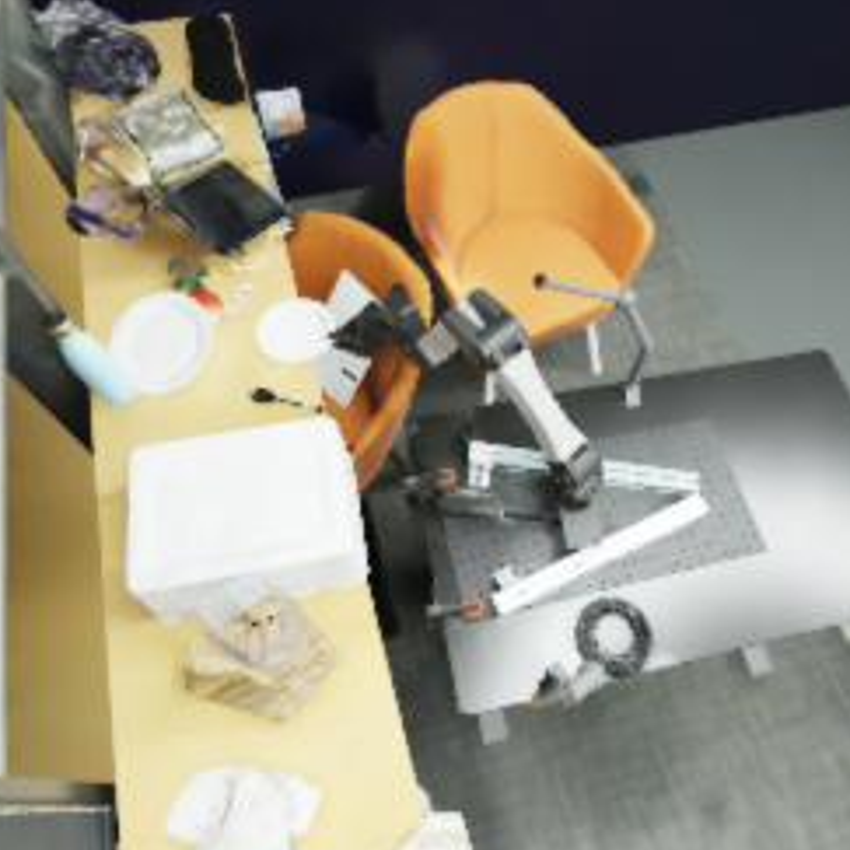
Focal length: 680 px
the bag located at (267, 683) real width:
9.4 inches.
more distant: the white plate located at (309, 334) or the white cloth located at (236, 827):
The white plate.
